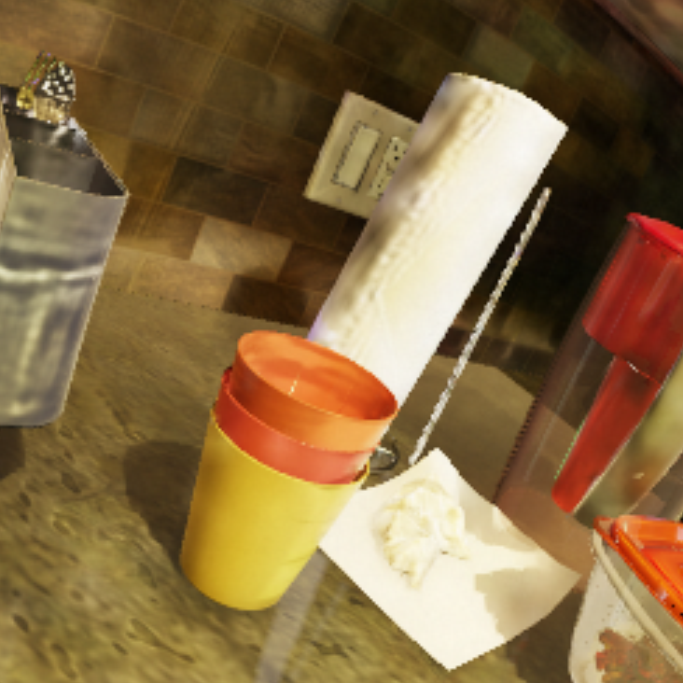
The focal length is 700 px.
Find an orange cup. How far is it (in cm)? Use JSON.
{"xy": [337, 410], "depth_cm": 34.2}
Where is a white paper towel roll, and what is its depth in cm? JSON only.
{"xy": [508, 132], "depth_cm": 41.5}
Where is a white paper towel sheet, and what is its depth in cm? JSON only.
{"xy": [508, 600], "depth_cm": 41.7}
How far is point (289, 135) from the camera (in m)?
0.637
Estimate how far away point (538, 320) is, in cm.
96.9
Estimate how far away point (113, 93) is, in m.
0.532
